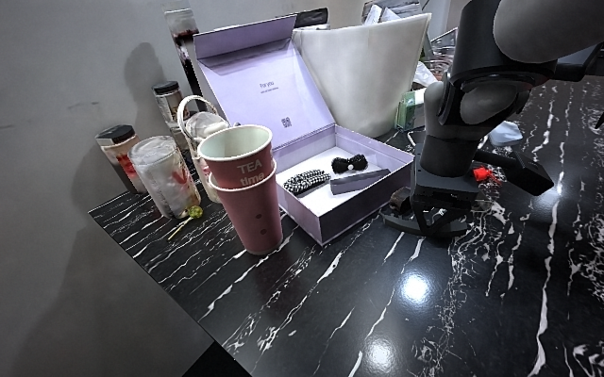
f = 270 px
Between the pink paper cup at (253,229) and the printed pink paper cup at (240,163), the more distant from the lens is the pink paper cup.
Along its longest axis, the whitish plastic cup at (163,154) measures 15.4 cm.
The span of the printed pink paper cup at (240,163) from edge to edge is 7.7 cm.
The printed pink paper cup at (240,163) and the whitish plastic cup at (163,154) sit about 21.2 cm from each other.
